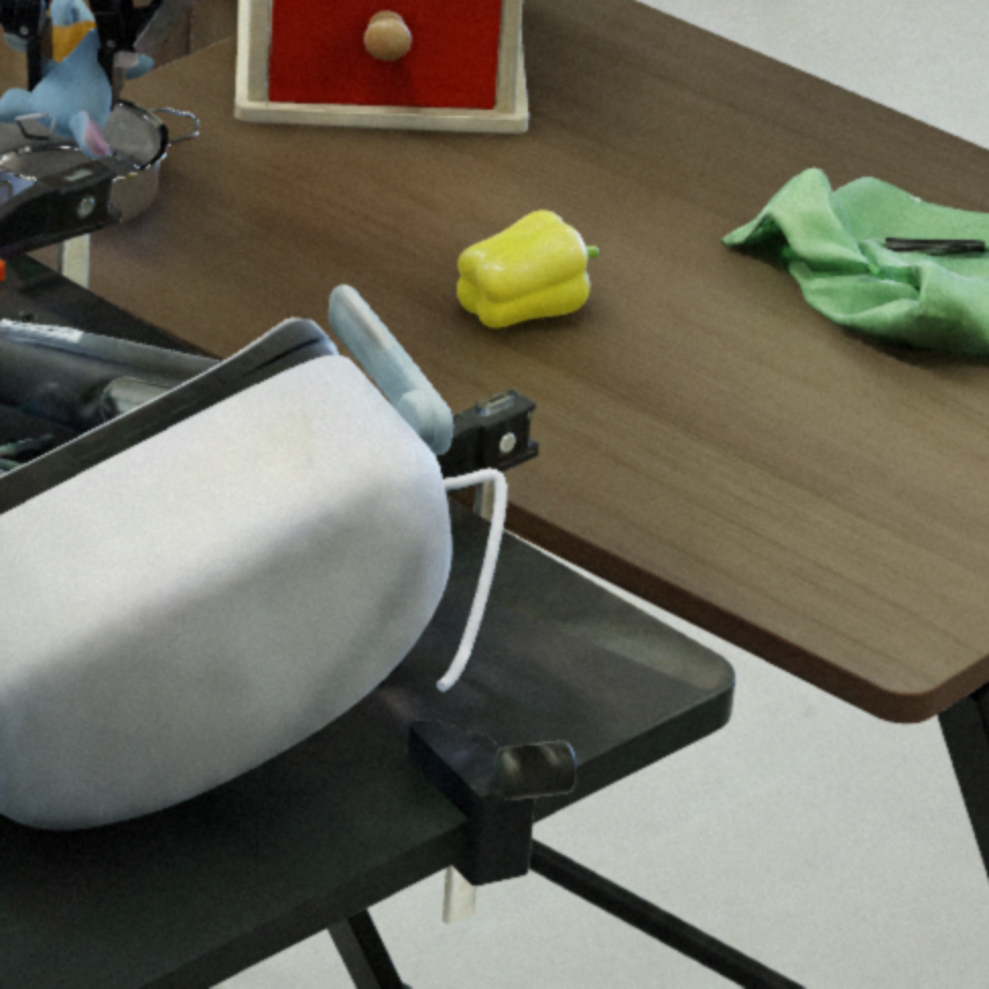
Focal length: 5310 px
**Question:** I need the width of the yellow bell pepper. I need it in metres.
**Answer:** ~0.06 metres.

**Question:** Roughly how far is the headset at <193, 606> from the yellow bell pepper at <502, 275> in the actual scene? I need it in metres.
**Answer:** ~0.60 metres.

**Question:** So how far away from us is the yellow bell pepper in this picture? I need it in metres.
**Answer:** ~2.49 metres.

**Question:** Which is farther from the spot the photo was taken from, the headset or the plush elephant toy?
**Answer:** The plush elephant toy.

